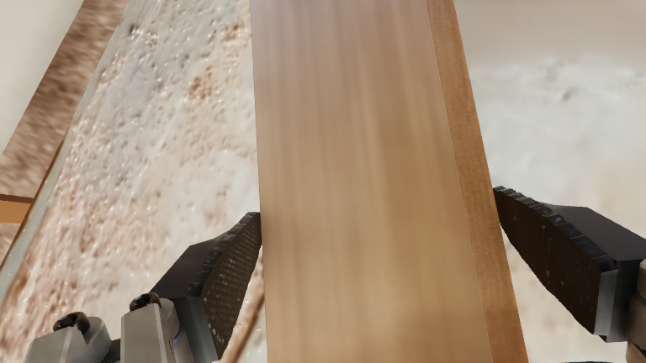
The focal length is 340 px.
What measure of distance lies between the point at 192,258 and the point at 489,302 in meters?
0.086

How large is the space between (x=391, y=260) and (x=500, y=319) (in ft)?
0.114

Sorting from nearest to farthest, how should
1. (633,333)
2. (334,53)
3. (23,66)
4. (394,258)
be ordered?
(633,333)
(394,258)
(334,53)
(23,66)

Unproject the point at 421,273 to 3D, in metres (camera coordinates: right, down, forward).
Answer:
(0.031, 0.029, 0.109)

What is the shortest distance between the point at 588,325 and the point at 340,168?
0.260 ft

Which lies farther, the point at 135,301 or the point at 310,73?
the point at 310,73

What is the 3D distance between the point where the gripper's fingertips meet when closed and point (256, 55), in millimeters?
78

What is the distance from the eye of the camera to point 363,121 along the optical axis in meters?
0.124

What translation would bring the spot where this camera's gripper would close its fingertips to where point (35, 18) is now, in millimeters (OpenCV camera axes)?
(-259, -146, 150)

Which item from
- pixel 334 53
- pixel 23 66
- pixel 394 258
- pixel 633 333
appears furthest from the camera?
pixel 23 66

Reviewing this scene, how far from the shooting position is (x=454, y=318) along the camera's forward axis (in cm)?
10.4

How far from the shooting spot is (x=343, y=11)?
0.135 metres

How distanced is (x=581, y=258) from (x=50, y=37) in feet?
1.308

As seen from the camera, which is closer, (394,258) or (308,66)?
(394,258)

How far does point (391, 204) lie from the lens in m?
0.115

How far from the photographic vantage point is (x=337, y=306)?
0.374ft

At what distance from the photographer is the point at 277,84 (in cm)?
13.7

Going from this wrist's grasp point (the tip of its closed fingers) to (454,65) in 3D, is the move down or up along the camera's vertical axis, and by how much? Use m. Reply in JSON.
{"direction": "up", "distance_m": 0.050}

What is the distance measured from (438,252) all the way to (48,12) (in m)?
0.368

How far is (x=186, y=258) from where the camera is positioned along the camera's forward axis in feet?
0.308

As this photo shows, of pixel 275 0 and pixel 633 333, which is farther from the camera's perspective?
pixel 275 0

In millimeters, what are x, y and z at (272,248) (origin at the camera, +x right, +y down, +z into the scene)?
(-18, 24, 124)

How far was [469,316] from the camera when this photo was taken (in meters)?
0.103

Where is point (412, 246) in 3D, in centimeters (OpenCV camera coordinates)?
(2.9, 2.1, 11.1)

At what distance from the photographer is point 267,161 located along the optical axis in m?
0.132

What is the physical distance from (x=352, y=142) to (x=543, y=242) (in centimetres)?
6.5

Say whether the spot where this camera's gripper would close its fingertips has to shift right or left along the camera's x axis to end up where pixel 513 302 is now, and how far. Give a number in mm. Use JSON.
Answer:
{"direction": "right", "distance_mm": 37}
